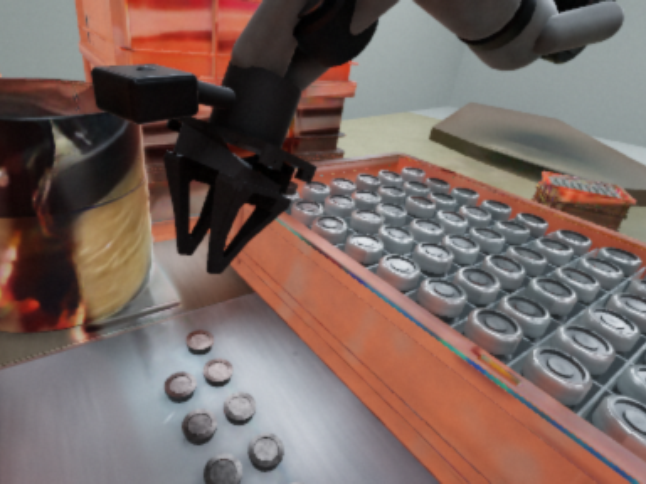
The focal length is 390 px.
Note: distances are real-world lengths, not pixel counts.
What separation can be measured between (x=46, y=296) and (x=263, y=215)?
19.4 centimetres

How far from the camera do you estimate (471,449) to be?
255mm

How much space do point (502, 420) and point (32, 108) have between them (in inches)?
19.18

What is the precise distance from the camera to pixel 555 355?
0.841 ft

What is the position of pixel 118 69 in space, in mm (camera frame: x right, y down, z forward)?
(-106, -90, 192)

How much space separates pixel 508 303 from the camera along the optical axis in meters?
0.294

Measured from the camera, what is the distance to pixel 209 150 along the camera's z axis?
25.7cm

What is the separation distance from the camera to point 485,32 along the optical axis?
0.343m

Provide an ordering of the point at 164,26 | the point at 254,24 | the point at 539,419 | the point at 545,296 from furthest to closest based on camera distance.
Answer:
the point at 164,26, the point at 545,296, the point at 254,24, the point at 539,419

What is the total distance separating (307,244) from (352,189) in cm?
16.4

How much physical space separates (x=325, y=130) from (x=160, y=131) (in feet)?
0.757

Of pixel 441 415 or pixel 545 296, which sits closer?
pixel 441 415

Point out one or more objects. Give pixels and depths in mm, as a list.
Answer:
- drum (73, 222): 286 mm
- cap (270, 459): 250 mm

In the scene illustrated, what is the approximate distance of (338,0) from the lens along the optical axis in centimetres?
22.9

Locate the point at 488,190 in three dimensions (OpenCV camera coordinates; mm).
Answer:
(203, -64, 512)

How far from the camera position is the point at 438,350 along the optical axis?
24.4cm

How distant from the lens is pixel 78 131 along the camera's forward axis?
10.45 inches

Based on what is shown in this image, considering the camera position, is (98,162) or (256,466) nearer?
(256,466)
